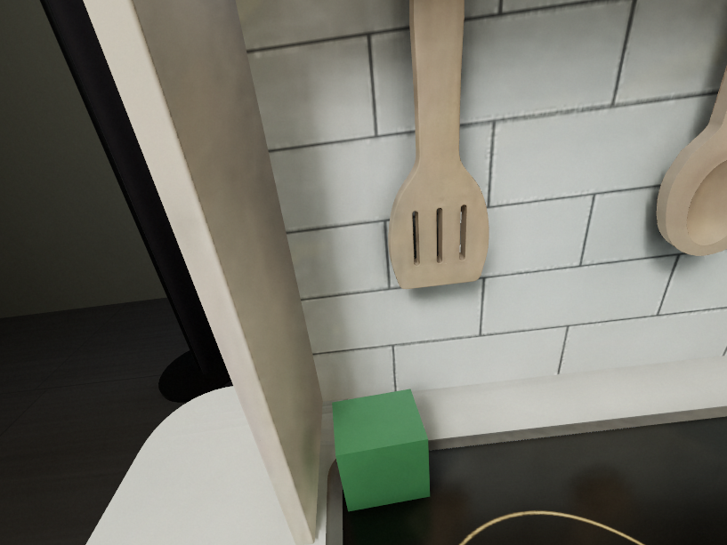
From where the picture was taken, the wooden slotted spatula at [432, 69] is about 114mm away.
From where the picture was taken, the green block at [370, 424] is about 144mm away.
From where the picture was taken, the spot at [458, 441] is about 176mm away.
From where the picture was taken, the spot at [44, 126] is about 1215mm away.
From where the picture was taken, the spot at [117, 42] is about 59mm away.
